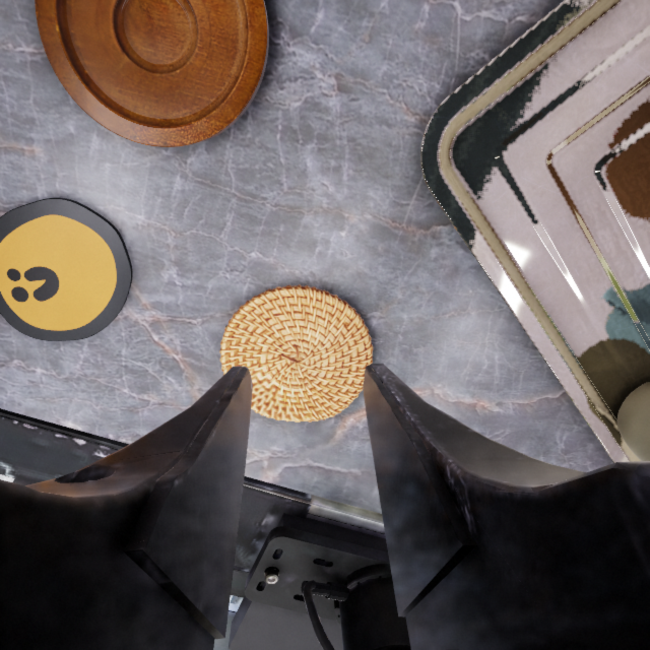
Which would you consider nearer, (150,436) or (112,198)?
(150,436)

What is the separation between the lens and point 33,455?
0.332 m

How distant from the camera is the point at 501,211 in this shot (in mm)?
285

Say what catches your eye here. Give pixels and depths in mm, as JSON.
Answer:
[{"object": "woven tan coaster", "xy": [305, 348], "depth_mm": 305}]

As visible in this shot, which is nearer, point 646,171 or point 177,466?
point 177,466

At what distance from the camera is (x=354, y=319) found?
0.300m

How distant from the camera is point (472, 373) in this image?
0.330m

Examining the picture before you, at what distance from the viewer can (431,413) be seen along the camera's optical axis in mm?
101

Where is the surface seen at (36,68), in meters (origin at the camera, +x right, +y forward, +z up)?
(-0.150, 0.244, 0.133)

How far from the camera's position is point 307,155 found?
26.8cm

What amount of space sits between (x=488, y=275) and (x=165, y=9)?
0.741 ft

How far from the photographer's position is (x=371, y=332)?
0.313 meters

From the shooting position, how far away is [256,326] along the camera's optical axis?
298 millimetres

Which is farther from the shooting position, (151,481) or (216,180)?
(216,180)

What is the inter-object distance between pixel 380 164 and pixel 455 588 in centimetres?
24.0

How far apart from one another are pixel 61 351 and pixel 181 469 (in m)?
0.273

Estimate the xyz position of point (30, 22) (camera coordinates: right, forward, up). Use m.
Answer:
(-0.147, 0.236, 0.152)

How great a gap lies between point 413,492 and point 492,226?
0.771ft
